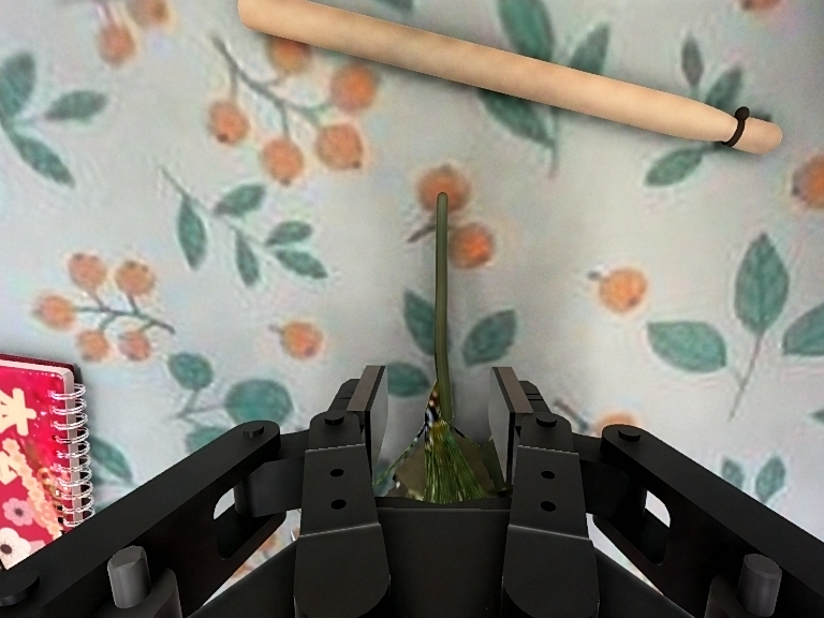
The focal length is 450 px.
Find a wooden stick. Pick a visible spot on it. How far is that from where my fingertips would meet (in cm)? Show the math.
Where the fingertips would meet: at (438, 399), depth ≈ 15.4 cm
Wooden stick: at (445, 58), depth ≈ 18.6 cm
Ahead = object depth - fingertip depth = 18.6 - 15.4 = 3.2 cm
Right of the fingertips ≈ 0.3 cm
Down from the fingertips ≈ -13.3 cm
Distance = √(ahead² + right² + down²) = √(3.2² + 0.3² + (-13.3)²) = 13.7 cm
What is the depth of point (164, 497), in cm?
8.4
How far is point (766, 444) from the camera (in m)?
0.241
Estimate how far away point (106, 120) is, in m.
0.211
